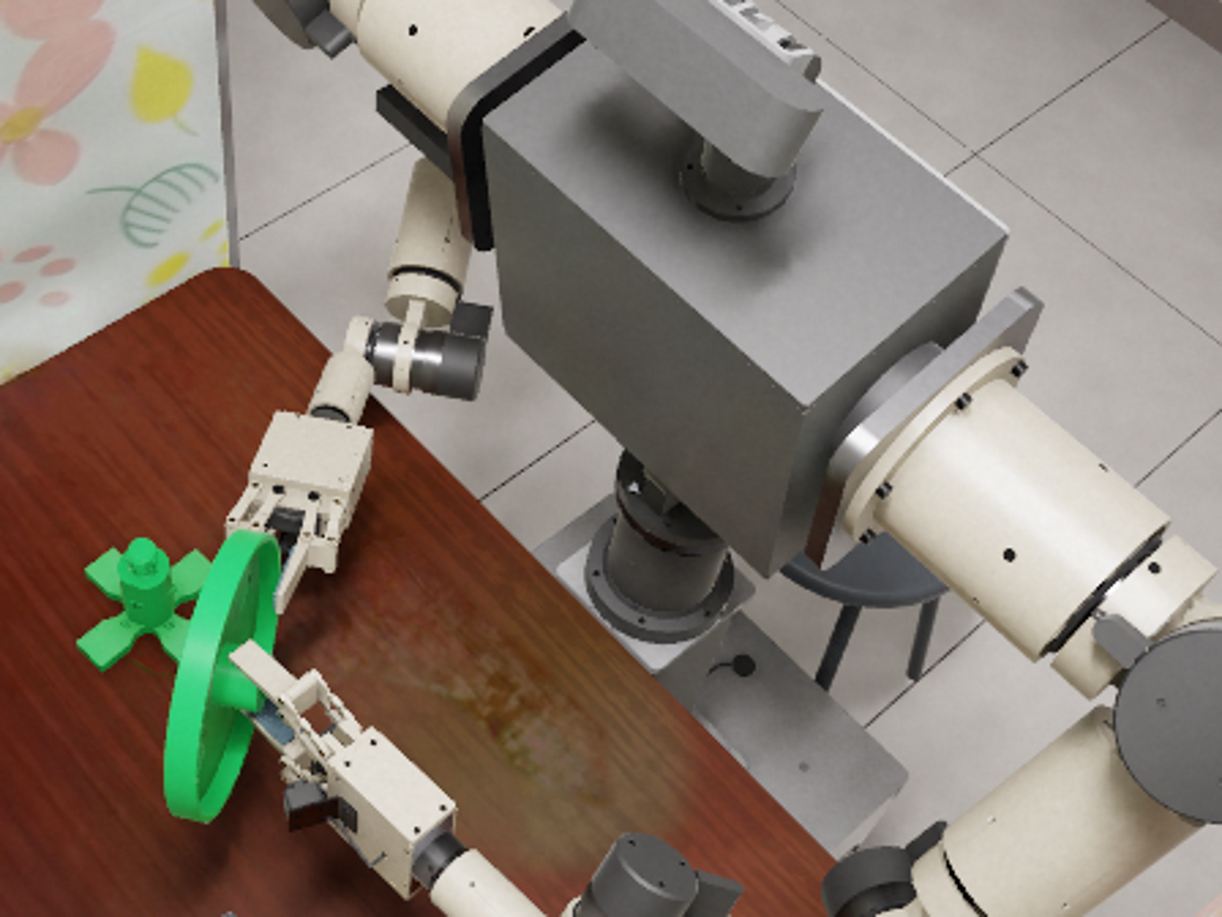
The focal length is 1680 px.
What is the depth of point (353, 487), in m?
1.32
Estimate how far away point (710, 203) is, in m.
1.02
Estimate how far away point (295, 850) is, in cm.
134.2
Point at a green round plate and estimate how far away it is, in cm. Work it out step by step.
Location: (214, 637)
Endpoints: (192, 818), (255, 532)
Size in the image = √((255 - 192)² + (818 - 532)²) = 293 px
Physical size ≈ 19.5 cm
Depth = focal length · physical size / size in the image = 1680 · 19.5 / 293 = 111.8 cm
